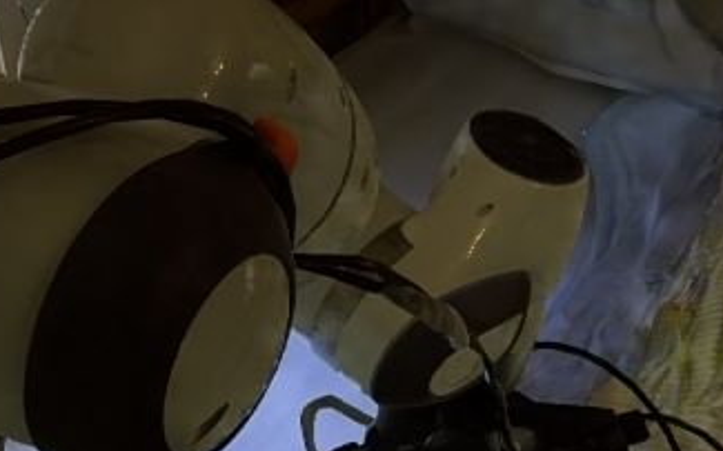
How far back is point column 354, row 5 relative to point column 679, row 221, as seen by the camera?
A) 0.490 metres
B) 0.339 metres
A)
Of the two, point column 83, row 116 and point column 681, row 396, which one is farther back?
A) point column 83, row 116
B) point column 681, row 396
B)
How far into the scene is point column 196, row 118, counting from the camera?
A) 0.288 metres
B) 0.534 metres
B)
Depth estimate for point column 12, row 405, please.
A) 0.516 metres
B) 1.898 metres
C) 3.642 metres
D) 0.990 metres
A)
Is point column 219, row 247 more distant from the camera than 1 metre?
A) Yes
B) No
B)
